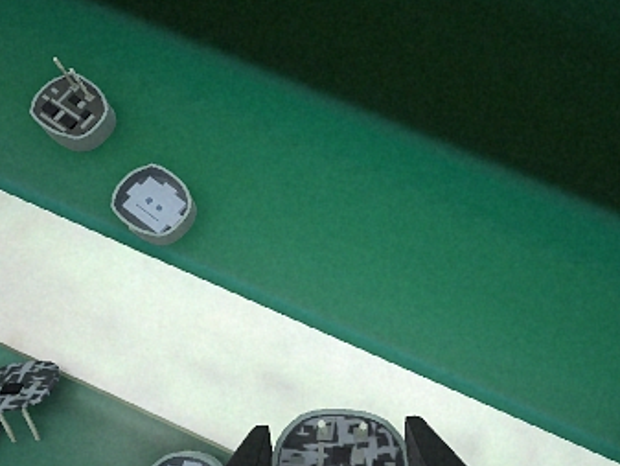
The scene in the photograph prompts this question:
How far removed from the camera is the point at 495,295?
196 mm

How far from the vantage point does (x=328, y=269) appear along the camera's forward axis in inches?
7.87

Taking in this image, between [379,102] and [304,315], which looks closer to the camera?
[304,315]

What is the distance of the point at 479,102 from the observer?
226 mm

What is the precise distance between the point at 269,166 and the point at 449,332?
97mm

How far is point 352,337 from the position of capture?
0.190m

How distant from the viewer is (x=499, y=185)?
21.2cm

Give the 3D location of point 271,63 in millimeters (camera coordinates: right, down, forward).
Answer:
(-16, -71, 233)

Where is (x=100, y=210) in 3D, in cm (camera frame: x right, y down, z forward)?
(-8.1, -0.8, 20.9)

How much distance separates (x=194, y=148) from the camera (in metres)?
0.219

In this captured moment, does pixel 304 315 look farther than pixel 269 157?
No

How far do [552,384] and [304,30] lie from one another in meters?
0.179

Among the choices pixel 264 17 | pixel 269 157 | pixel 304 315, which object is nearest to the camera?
pixel 304 315

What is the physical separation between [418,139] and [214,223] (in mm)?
91

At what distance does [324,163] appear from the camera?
216 mm

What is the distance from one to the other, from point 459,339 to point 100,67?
18.5 centimetres

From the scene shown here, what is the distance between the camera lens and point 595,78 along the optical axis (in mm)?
231

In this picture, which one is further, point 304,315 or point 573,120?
point 573,120

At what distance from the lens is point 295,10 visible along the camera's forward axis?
24.3 centimetres

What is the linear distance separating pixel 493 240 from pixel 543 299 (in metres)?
0.030

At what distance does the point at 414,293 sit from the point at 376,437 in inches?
3.83

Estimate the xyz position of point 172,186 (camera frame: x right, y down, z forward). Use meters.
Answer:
(-0.053, -0.017, 0.207)

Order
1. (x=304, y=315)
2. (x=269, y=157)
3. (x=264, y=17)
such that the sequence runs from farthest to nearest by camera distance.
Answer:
(x=264, y=17) > (x=269, y=157) > (x=304, y=315)
